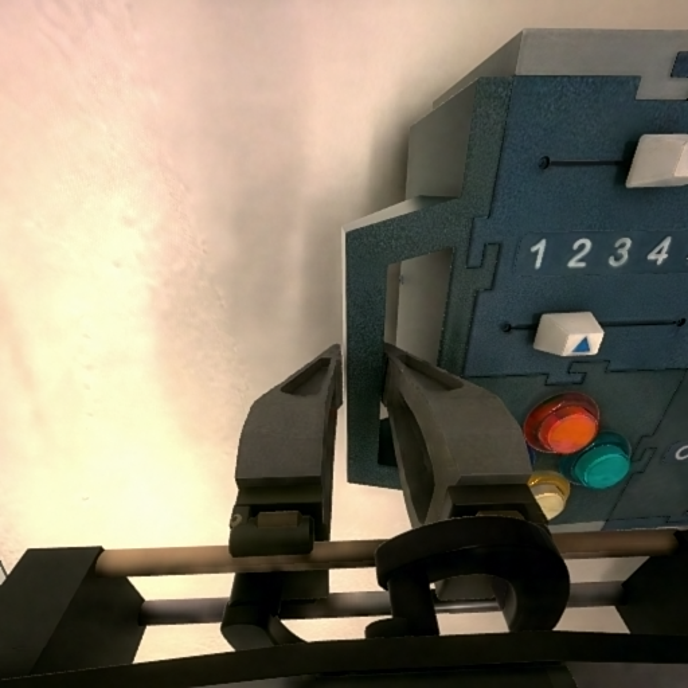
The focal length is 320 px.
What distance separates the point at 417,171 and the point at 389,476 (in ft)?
0.47

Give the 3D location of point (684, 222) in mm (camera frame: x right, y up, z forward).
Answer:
(118, 42, 112)

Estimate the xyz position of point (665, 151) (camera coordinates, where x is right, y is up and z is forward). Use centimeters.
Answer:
(9.1, 5.4, 9.1)

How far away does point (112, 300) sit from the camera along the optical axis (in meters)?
0.20

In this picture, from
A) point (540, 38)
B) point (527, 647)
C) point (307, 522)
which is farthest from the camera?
point (540, 38)

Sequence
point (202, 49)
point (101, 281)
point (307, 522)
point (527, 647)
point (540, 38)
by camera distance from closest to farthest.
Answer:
point (527, 647)
point (307, 522)
point (540, 38)
point (202, 49)
point (101, 281)

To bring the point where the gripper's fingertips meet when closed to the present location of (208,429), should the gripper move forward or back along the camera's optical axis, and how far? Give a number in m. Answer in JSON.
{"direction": "forward", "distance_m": 0.096}

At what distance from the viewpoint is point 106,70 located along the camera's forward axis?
15.1 centimetres

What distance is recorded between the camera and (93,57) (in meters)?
0.15

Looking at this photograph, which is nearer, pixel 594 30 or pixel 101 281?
pixel 594 30

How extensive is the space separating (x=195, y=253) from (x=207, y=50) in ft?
0.31

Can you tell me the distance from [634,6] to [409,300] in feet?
0.57

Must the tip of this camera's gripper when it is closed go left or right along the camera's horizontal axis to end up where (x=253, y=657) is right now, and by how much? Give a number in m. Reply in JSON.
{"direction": "left", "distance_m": 0.018}

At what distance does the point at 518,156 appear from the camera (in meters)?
0.10

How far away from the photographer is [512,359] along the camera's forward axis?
13.3 centimetres

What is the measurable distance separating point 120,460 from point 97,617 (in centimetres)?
22.3

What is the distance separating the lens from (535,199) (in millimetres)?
106

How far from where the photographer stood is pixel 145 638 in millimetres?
355

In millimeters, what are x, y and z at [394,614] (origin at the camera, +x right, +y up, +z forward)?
(8, -41, 49)

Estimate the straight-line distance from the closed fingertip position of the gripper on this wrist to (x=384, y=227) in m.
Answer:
0.06

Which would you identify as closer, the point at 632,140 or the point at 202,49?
the point at 632,140

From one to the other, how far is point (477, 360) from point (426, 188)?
0.07 metres

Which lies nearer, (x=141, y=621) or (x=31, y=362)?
(x=141, y=621)

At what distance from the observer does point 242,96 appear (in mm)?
159

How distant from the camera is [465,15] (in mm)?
152

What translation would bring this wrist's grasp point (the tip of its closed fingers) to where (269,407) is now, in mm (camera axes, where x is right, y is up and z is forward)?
(-27, -7, -61)

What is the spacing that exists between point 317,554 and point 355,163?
0.18m
